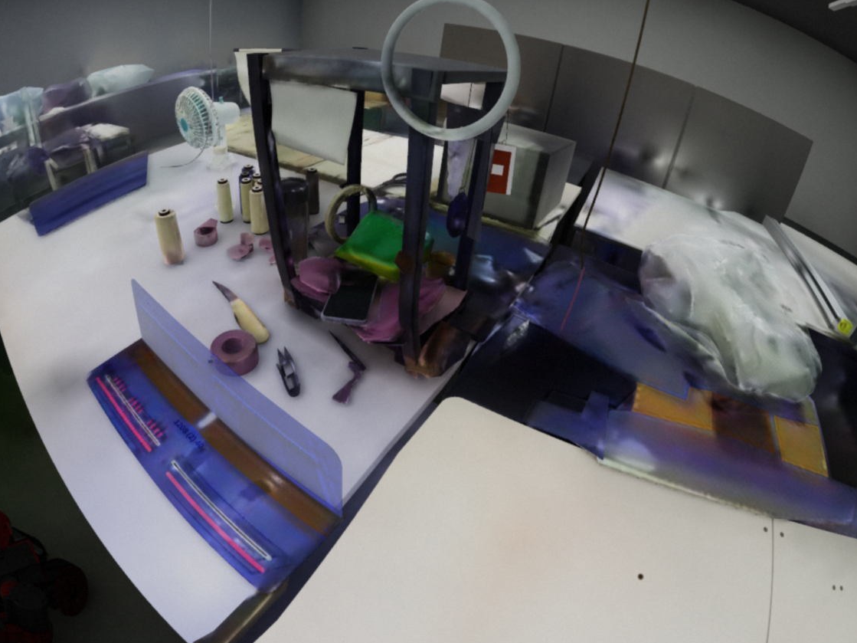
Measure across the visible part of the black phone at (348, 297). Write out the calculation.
Real span ≈ 7.1 cm
Endpoints: (333, 294), (372, 303)
Span in the image = √((372 − 333)² + (303 − 294)²) = 40 px
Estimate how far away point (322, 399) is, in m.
0.592
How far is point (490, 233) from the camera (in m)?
1.096
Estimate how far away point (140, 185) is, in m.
1.106
